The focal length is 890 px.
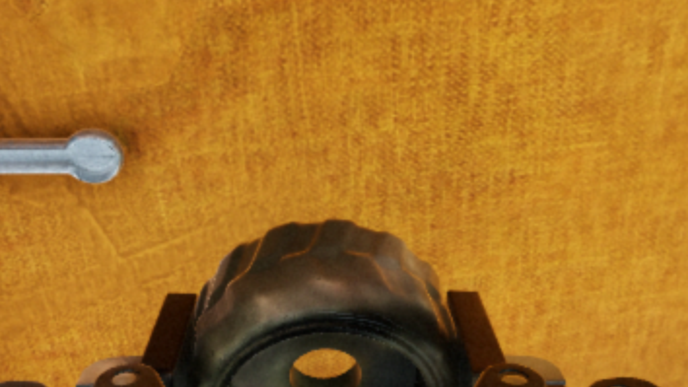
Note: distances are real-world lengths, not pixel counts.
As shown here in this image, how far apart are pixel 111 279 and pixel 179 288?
0.89 inches

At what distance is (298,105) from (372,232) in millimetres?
86

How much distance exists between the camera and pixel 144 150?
27.0 centimetres

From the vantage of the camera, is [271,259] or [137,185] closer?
[271,259]

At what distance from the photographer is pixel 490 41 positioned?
0.261 m

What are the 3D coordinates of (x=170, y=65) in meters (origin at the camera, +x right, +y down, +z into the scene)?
(-0.050, -0.037, 0.256)

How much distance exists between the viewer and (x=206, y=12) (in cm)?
24.9

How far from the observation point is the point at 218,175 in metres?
0.277

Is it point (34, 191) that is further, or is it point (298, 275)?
point (34, 191)

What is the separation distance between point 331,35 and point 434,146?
4.9 centimetres

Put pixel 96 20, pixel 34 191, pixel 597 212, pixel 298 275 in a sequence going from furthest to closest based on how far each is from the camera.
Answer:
pixel 597 212 > pixel 34 191 > pixel 96 20 > pixel 298 275

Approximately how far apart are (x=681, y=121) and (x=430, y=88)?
8.2 cm

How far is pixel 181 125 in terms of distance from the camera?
266 mm

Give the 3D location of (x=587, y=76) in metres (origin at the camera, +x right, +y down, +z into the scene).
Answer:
(0.074, -0.035, 0.270)

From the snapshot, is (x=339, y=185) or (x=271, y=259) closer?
(x=271, y=259)

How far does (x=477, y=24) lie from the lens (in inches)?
10.15

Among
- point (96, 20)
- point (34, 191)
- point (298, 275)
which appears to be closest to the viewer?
point (298, 275)

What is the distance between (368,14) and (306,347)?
10.9 cm

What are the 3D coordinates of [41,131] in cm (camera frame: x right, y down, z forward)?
(-9.0, -1.9, 26.3)

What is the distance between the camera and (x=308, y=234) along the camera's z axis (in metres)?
0.186

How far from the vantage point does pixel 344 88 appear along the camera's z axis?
265 mm

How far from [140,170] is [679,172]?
0.173m

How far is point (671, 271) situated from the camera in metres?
0.313
